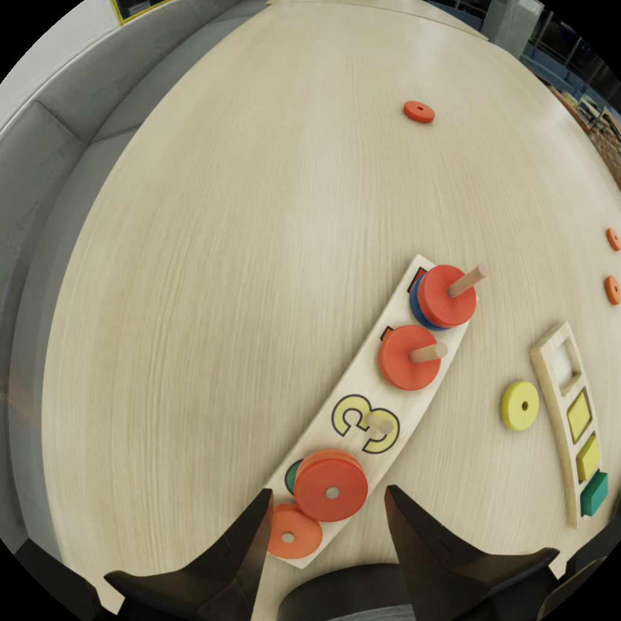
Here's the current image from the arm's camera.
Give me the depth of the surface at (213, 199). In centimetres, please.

Estimated at 19.1 cm.

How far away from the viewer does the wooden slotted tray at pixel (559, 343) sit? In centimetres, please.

Around 14.6 cm.

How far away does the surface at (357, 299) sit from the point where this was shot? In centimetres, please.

About 16.9 cm from the camera.

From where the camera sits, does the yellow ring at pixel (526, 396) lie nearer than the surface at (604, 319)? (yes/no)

yes

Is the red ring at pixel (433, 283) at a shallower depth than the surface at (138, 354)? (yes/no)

yes

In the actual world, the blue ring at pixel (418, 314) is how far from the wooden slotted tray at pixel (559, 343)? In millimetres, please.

Around 140 mm.

